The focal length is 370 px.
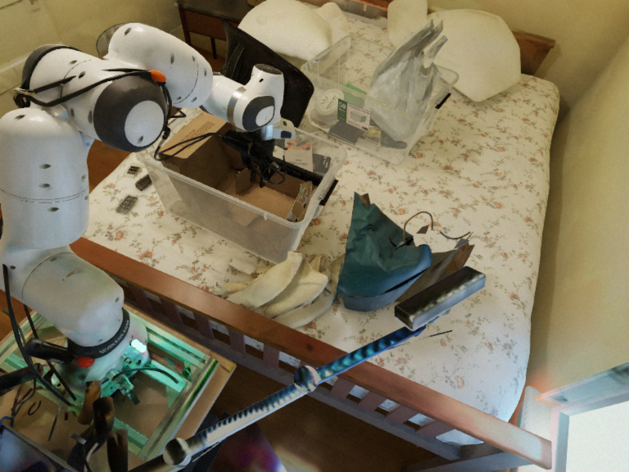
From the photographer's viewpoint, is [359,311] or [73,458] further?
[359,311]

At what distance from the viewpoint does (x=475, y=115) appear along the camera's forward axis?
1865 mm

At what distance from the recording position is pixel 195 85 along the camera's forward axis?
645mm

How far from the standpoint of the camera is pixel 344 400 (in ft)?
3.797

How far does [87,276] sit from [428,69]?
1317 millimetres

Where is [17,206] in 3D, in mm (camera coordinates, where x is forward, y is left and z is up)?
(510, 408, 40)

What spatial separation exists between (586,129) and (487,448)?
1.727 meters

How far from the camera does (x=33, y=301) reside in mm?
598

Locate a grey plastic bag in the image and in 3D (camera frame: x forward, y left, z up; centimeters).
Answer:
(415, 81), at (147.2, -40.1, 61.3)

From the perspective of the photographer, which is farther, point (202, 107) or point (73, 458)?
point (202, 107)

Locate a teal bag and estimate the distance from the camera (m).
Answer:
(370,236), 1.009 m

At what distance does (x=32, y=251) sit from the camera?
0.588 m

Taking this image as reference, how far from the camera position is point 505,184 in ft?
5.137

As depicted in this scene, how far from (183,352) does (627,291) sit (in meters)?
1.243

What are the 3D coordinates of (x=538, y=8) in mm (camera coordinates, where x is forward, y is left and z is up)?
(2023, -1221, 1239)

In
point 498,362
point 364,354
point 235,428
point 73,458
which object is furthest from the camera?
point 498,362

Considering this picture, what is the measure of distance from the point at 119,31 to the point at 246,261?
74.5 centimetres

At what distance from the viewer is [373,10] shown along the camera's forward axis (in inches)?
88.38

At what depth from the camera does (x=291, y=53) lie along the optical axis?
165.0cm
